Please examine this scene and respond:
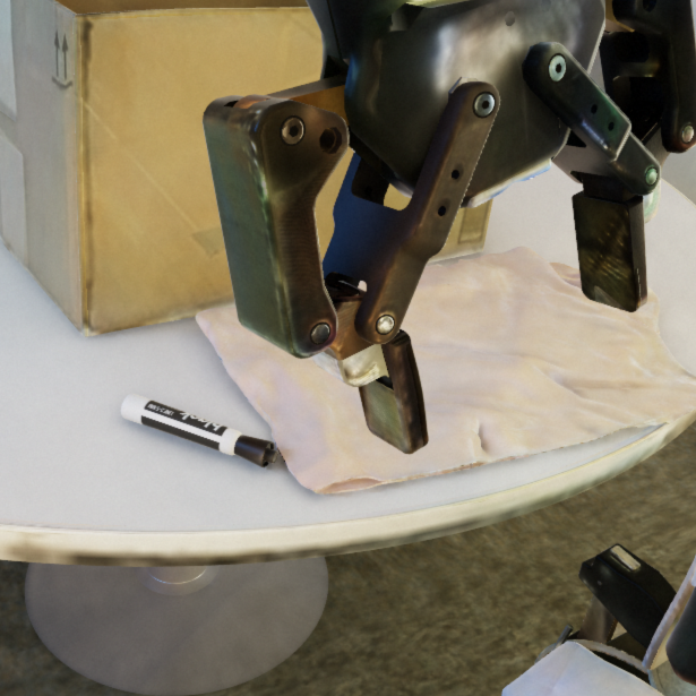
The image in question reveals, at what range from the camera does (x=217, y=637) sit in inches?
54.38

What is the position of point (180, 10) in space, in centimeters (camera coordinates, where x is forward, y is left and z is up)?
(65.8, 12.3, 24.7)

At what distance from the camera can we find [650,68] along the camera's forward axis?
0.260 metres

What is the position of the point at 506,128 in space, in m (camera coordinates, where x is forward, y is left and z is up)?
(0.227, -0.040, 0.056)

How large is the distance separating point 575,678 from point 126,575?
49.93 inches

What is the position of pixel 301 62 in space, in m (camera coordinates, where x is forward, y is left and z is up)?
(0.744, 0.038, 0.236)

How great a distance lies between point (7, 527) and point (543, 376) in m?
0.434

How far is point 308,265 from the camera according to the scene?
20.2cm

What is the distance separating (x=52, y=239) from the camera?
0.762 metres

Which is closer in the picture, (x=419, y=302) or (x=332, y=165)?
(x=332, y=165)

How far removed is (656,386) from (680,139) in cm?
55.0

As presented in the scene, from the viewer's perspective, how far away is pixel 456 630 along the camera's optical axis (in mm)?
1456

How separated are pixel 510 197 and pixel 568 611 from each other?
752 millimetres

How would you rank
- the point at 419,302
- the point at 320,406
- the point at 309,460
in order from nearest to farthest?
the point at 309,460 < the point at 320,406 < the point at 419,302

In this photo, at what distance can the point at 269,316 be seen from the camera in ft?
0.685

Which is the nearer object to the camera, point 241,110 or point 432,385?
point 241,110

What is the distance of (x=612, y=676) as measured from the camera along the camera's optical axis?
0.297 metres

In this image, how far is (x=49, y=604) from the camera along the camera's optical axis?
4.595 ft

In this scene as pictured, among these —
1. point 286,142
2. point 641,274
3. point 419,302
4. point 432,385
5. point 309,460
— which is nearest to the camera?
point 286,142

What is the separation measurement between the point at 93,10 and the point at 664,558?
4.419ft

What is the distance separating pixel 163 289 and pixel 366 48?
0.594m

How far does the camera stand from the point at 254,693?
1.307m

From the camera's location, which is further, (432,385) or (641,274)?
(432,385)
